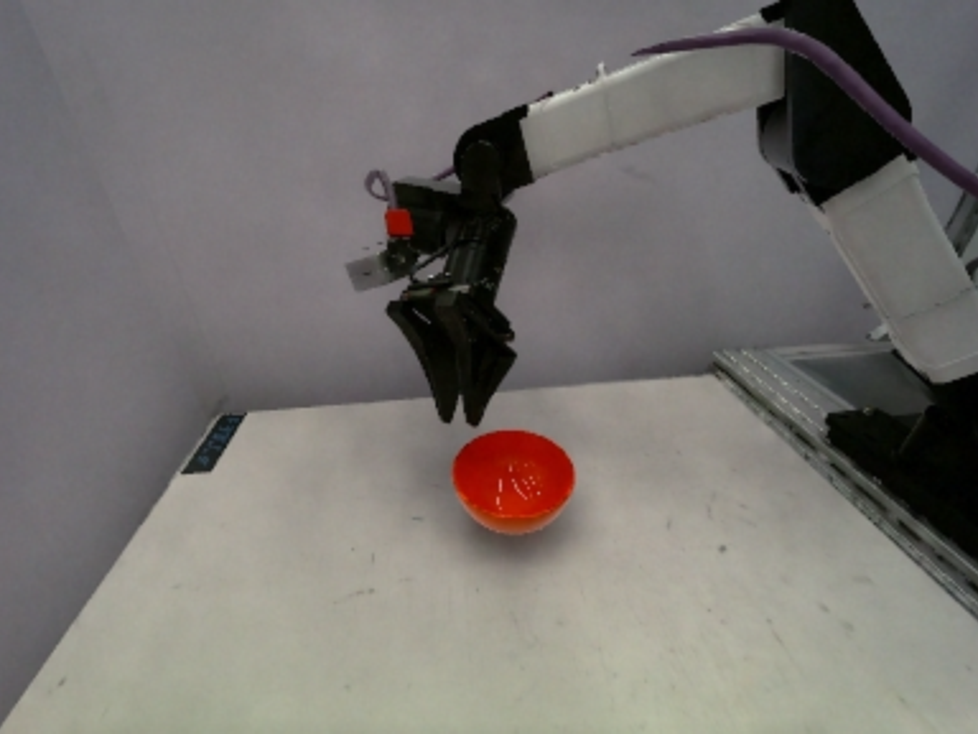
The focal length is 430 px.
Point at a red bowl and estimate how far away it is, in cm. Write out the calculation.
Pixel: (541, 475)
Endpoints: (453, 481), (574, 481)
Apparent size = 574 - 453 = 121 px
Real size ≈ 11.3 cm
Depth = focal length · real size / apparent size = 430 · 11.3 / 121 = 40.2 cm
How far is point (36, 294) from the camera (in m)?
0.389
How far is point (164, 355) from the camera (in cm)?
56.4
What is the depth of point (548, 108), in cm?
33.7
